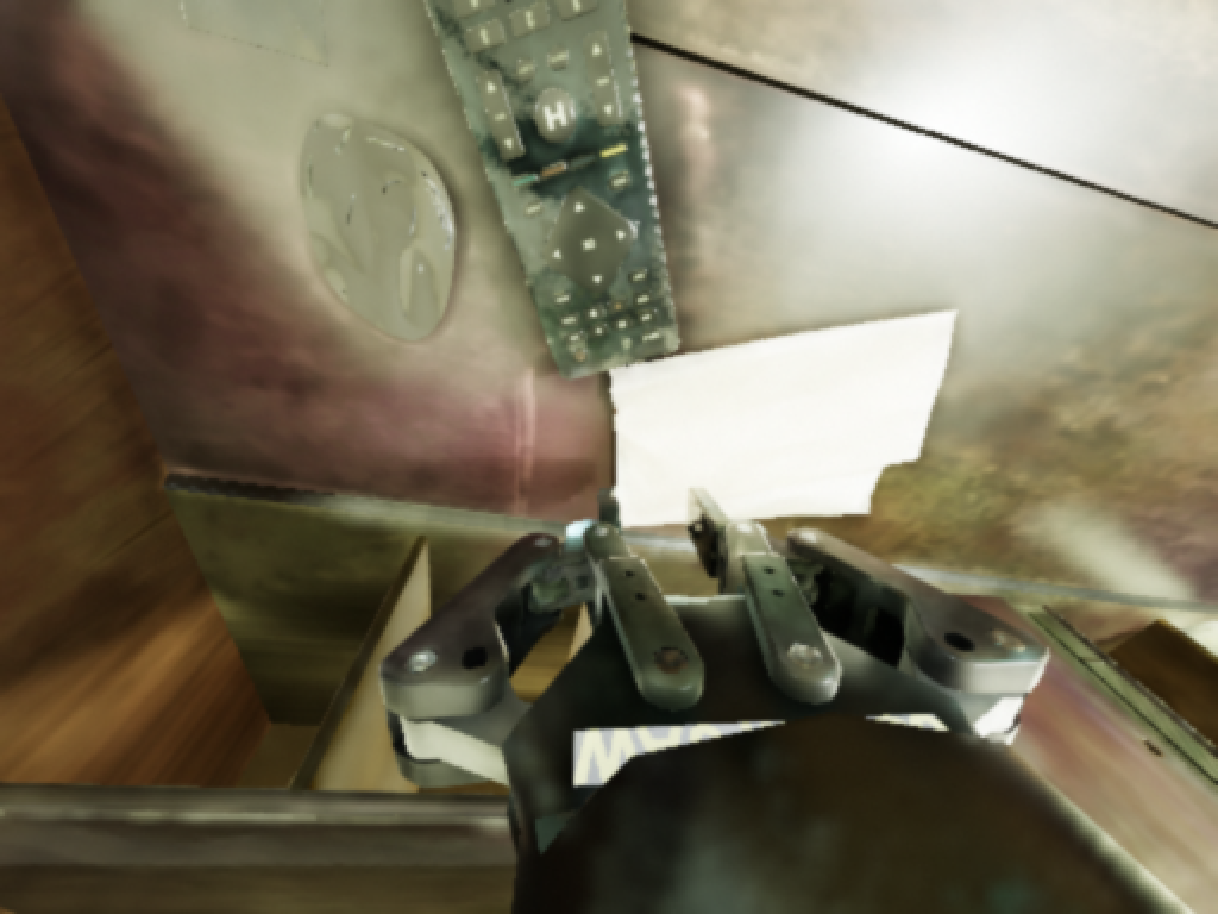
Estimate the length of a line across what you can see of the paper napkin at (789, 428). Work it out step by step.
Physical size: about 17.5 cm
Opposite edges: (616, 453), (932, 408)
Size in pixels = sqrt((932 - 616)^2 + (453 - 408)^2) = 319 px
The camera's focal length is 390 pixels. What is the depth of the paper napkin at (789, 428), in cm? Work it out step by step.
Distance from the camera = focal length * physical size / size in pixels = 390 * 17.5 / 319 = 21.4 cm
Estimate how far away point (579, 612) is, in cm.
28.8
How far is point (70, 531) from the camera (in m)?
0.174
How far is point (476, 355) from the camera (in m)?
0.191
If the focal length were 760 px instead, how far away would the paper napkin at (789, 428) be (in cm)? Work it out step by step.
Distance from the camera = focal length * physical size / size in pixels = 760 * 17.5 / 319 = 41.7 cm
